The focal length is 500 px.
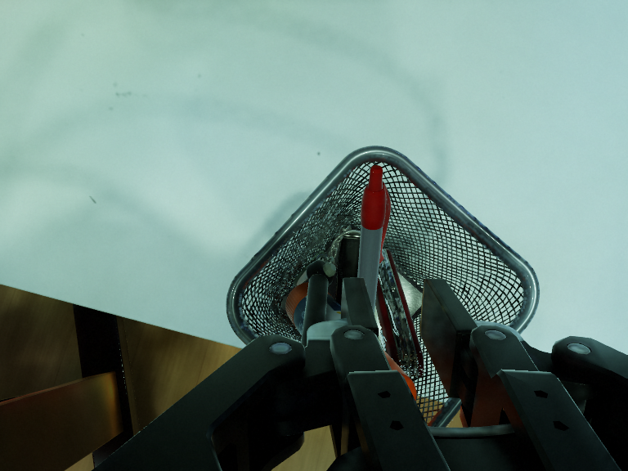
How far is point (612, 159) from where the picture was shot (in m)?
0.321

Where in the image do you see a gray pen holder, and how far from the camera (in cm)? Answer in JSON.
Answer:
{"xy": [338, 174], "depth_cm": 20.0}

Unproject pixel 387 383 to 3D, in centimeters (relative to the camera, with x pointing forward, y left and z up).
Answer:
(9.8, -1.4, -2.9)

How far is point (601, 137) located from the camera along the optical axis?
32.3 centimetres

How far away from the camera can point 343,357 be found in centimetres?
11.3

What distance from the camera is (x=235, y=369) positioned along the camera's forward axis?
0.358 feet

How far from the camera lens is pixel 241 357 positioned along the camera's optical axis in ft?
0.372

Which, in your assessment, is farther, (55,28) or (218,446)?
(55,28)

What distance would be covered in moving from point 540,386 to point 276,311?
17.9 cm

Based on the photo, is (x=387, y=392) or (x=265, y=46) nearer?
(x=387, y=392)

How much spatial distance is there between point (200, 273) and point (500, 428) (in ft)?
0.759

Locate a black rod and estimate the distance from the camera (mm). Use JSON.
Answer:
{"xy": [318, 293], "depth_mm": 249}

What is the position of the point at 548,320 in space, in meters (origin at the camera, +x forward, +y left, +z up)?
(0.304, -0.144, -0.052)

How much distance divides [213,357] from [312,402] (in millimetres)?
933

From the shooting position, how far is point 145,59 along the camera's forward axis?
0.322 metres

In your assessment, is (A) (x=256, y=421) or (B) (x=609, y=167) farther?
(B) (x=609, y=167)

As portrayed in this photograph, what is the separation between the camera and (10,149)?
310 mm

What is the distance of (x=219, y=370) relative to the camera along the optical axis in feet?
0.357

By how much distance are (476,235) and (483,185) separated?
5.03 inches
